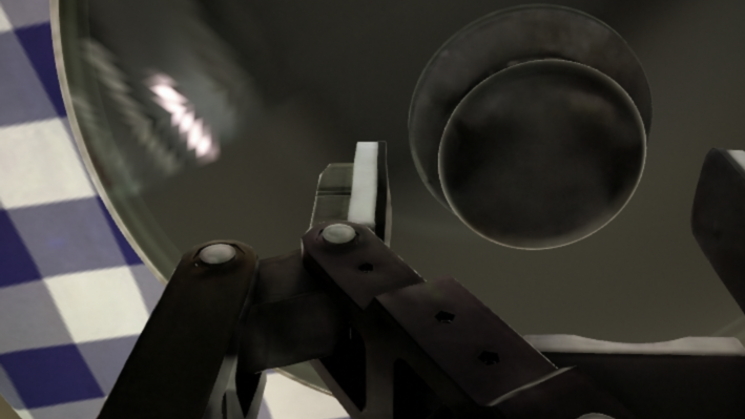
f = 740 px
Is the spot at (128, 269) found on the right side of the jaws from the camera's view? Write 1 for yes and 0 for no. 0
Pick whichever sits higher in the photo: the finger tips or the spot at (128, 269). In the photo, the finger tips appear higher than the spot at (128, 269).
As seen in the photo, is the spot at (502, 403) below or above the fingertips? In the photo, the spot at (502, 403) is below the fingertips.
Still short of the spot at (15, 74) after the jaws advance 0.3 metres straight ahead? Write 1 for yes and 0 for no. 0
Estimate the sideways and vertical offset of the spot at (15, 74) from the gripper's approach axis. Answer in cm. Move 19.4 centimetres left and 3.0 centimetres down.
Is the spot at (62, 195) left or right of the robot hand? The spot at (62, 195)? left.
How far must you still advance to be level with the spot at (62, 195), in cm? Approximately 14.8 centimetres.
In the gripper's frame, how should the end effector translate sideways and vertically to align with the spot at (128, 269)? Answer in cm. Shift 16.5 centimetres left and 13.1 centimetres down.
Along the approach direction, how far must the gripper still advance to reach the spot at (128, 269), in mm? 148 millimetres.
